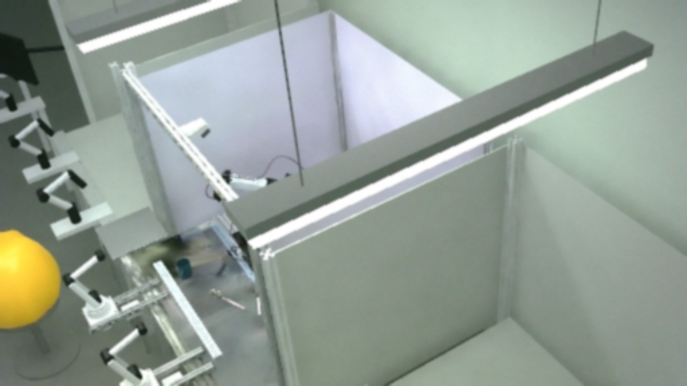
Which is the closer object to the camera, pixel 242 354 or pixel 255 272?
pixel 255 272

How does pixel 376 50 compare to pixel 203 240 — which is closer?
pixel 376 50

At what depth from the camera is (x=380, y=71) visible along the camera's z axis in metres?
3.785

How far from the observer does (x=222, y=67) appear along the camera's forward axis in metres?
3.823

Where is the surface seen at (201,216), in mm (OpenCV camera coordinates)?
(-748, 124, 4228)

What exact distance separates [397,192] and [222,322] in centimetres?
115.4

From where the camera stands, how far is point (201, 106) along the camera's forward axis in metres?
3.875

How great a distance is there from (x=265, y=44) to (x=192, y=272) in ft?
3.850

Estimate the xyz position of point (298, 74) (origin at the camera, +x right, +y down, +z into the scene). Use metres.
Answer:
(-0.229, -0.606, 4.085)

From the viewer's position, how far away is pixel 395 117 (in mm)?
3837

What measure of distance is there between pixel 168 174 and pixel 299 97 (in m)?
0.785

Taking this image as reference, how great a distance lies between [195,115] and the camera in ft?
12.738

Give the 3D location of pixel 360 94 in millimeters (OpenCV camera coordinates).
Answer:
(85, -502, 4071)

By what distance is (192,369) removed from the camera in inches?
137.22

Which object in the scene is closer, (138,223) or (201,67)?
(201,67)

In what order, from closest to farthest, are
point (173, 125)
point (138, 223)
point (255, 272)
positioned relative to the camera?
point (255, 272) < point (173, 125) < point (138, 223)

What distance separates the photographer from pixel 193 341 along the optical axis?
360.5 centimetres

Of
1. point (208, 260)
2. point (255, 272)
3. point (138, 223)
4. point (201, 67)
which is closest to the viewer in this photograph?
point (255, 272)

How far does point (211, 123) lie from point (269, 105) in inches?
12.62

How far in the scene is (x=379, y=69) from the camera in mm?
3786

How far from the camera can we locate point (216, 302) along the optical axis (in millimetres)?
3781

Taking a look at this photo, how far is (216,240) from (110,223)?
631 mm

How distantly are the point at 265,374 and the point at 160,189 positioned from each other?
113.2 centimetres
